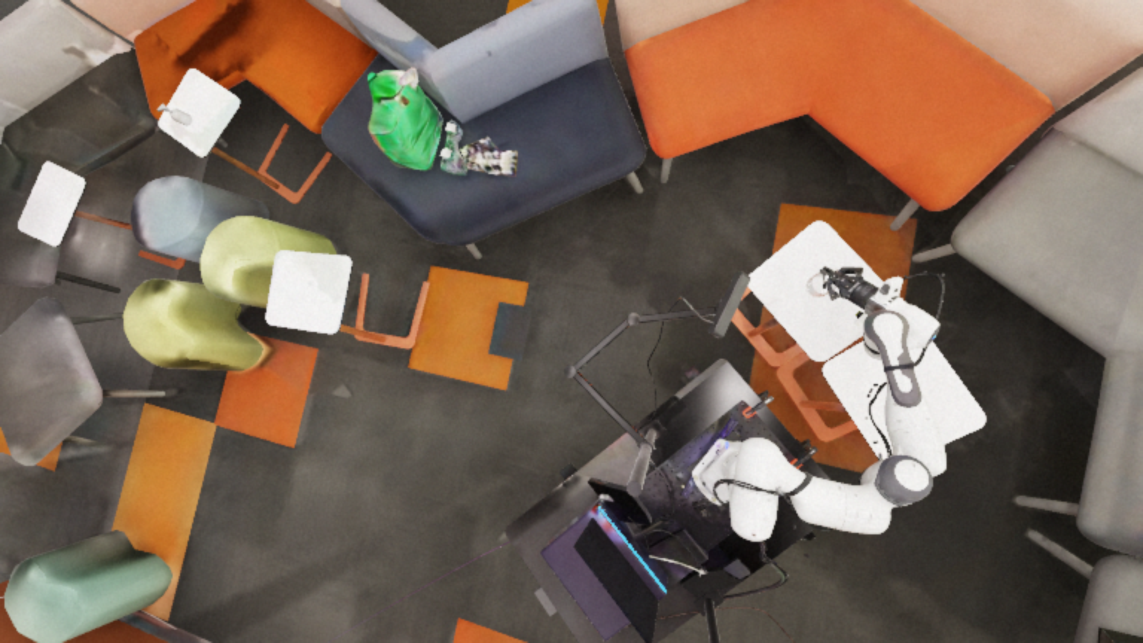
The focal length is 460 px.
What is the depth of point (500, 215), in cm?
215.8
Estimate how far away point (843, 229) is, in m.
2.249
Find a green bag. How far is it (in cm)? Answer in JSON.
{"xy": [411, 146], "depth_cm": 206.9}
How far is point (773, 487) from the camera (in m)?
1.139
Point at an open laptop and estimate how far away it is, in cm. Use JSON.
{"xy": [582, 549], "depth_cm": 128.6}
